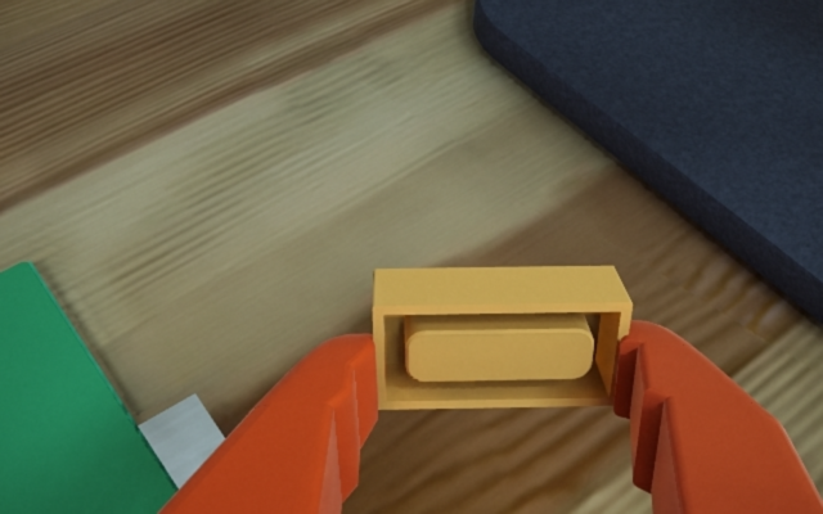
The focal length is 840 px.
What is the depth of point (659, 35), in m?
0.295
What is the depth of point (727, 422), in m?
0.085
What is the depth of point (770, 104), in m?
0.277
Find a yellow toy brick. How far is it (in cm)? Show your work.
Position in the image: (509, 325)
Opposite edges: (373, 339), (627, 335)
Span in the image = √((627 − 373)² + (339 − 335)²) = 254 px
Physical span ≈ 3.1 cm
Depth = focal length × physical span ÷ span in the image = 840 × 3.1 ÷ 254 = 10.3 cm
